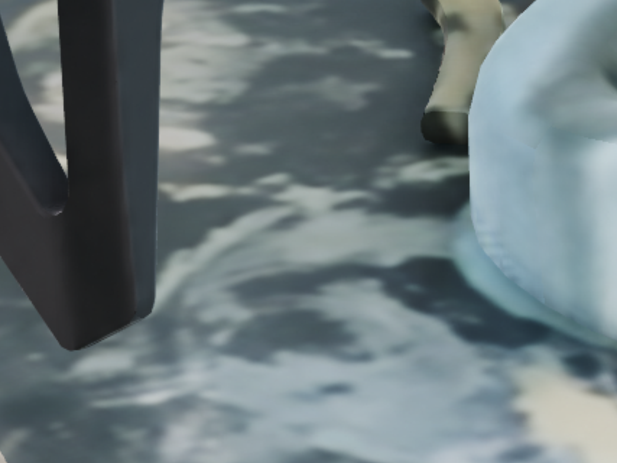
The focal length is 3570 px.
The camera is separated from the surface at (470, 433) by 434 millimetres.
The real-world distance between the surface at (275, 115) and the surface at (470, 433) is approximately 101 millimetres.
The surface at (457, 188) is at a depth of 497 millimetres.
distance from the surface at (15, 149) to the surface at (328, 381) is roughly 62 millimetres
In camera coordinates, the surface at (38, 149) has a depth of 407 millimetres.
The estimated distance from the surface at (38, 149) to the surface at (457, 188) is 104 millimetres.
